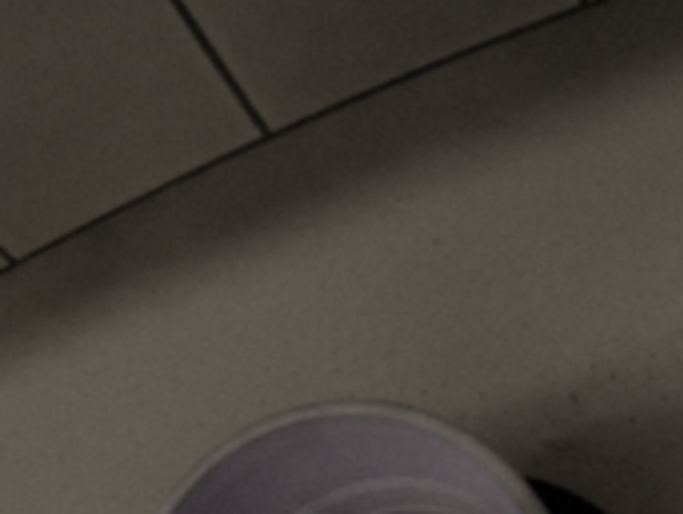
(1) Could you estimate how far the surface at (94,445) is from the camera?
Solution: 38.4 centimetres
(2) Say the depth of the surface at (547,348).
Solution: 30.8 centimetres
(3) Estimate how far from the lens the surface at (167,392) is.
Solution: 38.3 centimetres
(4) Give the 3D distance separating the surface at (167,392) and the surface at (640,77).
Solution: 29.1 centimetres
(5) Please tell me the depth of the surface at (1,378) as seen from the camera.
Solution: 44.9 centimetres
